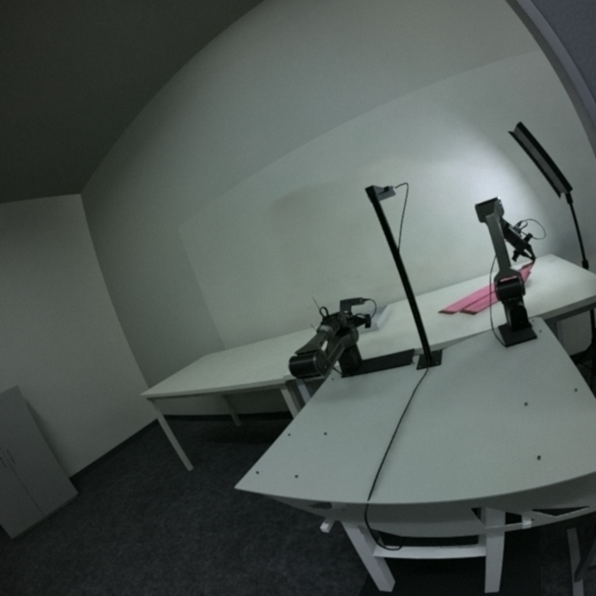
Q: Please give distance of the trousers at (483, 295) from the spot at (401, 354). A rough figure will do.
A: 0.6 metres
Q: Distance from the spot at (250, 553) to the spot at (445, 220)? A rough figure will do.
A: 2.0 metres
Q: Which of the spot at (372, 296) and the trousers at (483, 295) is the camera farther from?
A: the spot at (372, 296)
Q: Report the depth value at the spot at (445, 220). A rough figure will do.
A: 1.6 metres
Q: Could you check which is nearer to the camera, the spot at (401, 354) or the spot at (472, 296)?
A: the spot at (401, 354)
